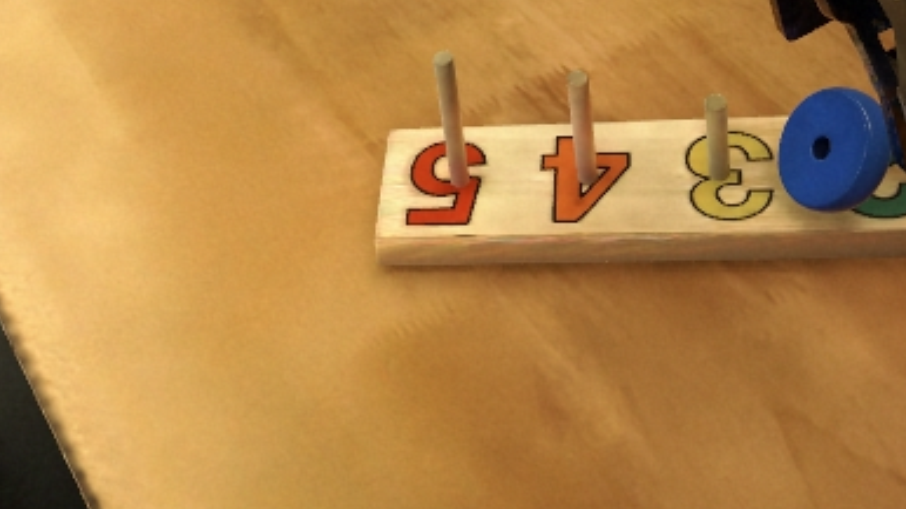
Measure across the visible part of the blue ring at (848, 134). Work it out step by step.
True span ≈ 3.8 cm
Edge pixels: (834, 86), (834, 212)
Span in the image = 212 - 86 = 126 px
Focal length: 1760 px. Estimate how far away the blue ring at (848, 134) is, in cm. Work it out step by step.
Depth = focal length · true span / span in the image = 1760 · 3.8 / 126 = 53.1 cm
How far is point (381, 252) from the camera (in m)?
0.569
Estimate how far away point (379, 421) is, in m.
0.527
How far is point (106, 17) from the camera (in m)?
0.706
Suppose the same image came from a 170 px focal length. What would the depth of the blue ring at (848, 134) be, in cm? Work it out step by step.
Depth = focal length · true span / span in the image = 170 · 3.8 / 126 = 5.1 cm
